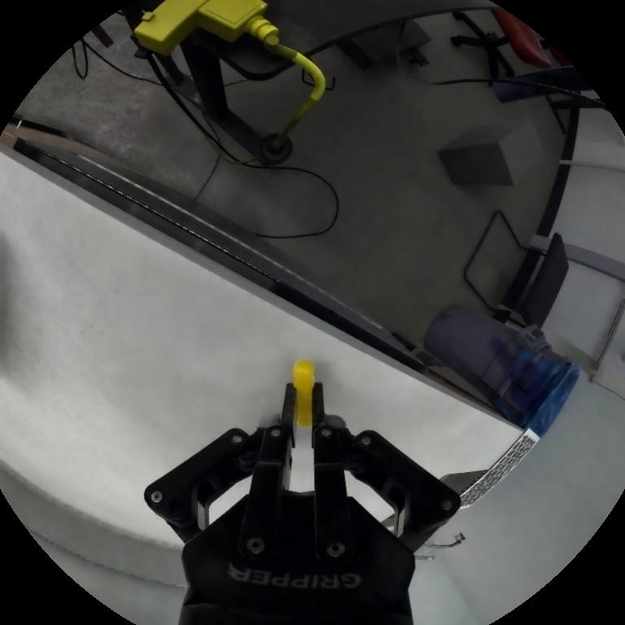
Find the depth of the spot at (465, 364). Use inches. The camera is 40.0 inches from the spot at (465, 364).
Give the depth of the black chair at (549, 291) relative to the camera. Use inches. About 36.9 inches.
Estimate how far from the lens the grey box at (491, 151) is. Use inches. Looks like 26.2 inches.
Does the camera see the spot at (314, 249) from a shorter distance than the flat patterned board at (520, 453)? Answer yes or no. no
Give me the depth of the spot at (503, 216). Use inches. About 46.0 inches from the camera.
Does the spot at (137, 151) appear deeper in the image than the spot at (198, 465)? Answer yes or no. yes
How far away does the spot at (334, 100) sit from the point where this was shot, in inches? I'd say 30.5 inches.
